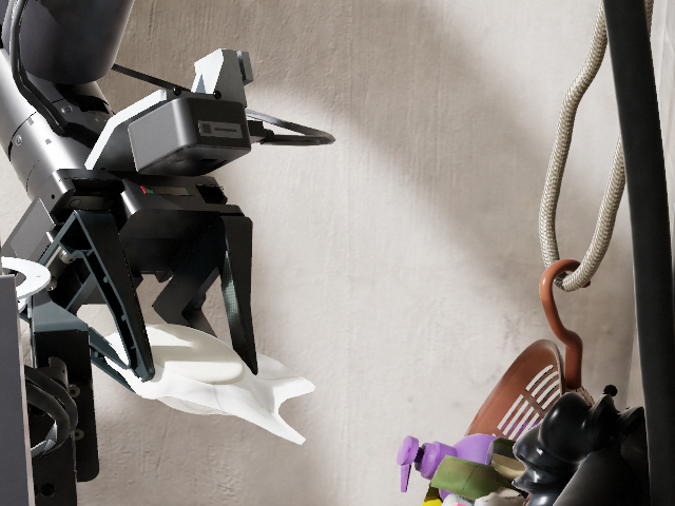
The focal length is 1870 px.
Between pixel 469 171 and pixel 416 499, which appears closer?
pixel 469 171

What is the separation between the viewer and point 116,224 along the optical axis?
34.39 inches

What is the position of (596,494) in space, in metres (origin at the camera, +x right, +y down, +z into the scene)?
(0.105, 0.098, 0.759)

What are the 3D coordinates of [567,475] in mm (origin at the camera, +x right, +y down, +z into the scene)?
(101, 97, 816)

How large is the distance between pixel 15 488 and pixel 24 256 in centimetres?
55.8

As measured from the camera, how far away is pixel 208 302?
139.8cm

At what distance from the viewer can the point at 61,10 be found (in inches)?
34.03

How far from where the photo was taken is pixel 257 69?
130.3 centimetres

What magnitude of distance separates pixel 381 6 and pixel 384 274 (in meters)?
0.21

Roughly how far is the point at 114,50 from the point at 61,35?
1.36 inches

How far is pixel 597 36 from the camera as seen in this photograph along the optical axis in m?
1.17

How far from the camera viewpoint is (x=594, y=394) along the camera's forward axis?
1430 mm

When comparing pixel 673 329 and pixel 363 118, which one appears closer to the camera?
pixel 673 329

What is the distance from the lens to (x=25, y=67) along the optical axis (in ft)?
2.94

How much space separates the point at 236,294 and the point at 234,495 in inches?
24.61

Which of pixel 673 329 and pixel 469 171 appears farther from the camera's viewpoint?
pixel 469 171

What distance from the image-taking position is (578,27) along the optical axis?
127.9cm
